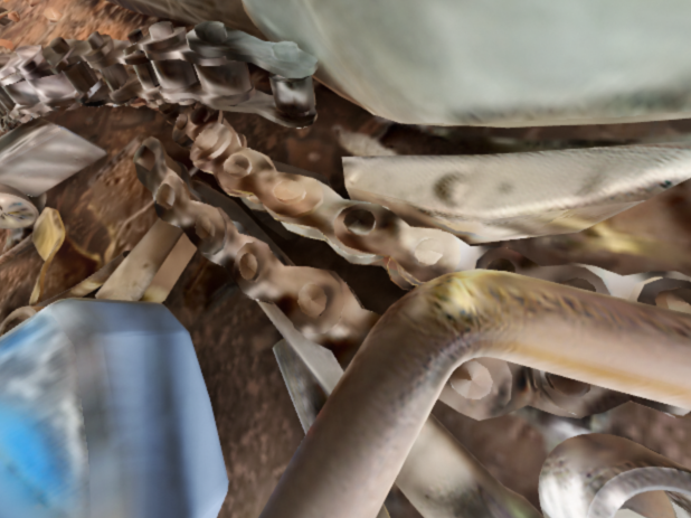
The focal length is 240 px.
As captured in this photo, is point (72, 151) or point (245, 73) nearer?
point (245, 73)

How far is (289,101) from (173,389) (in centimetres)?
8.9

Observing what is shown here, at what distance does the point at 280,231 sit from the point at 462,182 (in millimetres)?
64

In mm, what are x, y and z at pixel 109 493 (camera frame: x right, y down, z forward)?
(-45, 45, 44)

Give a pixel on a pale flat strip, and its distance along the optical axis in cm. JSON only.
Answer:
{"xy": [555, 195], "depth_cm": 5.8}

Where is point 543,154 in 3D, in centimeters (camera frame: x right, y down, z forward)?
(5.2, -2.7, 6.1)

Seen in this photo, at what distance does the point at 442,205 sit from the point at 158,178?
86 mm

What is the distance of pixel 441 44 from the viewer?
0.03 metres

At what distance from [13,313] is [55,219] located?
64 millimetres

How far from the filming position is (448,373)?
30mm

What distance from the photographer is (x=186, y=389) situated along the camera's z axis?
0.07 meters

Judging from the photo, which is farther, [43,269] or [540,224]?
[43,269]

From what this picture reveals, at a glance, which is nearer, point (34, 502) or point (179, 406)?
point (34, 502)

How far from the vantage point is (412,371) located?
1.11 inches

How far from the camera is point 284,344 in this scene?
0.08m

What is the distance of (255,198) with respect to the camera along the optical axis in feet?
0.24

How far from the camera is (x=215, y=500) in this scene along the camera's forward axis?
0.198 ft

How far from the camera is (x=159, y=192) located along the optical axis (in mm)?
68
